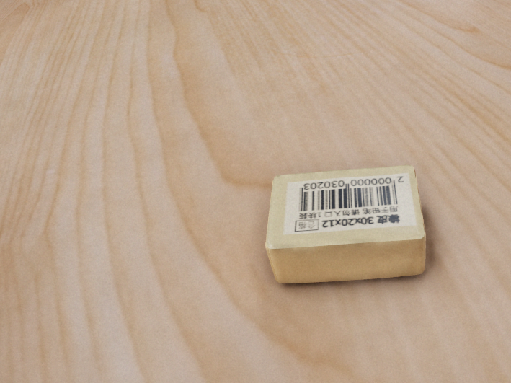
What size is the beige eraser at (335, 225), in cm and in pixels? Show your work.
Actual span ≈ 3.1 cm
Opposite edges: (266, 231), (422, 219)
Span in pixels = √((422 − 266)² + (231 − 219)²) = 156 px
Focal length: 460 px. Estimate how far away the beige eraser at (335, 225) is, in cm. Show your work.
Depth = focal length × actual span / span in pixels = 460 × 3.1 / 156 = 9.1 cm
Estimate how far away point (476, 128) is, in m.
0.123
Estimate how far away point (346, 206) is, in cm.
9.2
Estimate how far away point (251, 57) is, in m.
0.174
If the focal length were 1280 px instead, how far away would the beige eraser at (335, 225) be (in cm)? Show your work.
Depth = focal length × actual span / span in pixels = 1280 × 3.1 / 156 = 25.4 cm
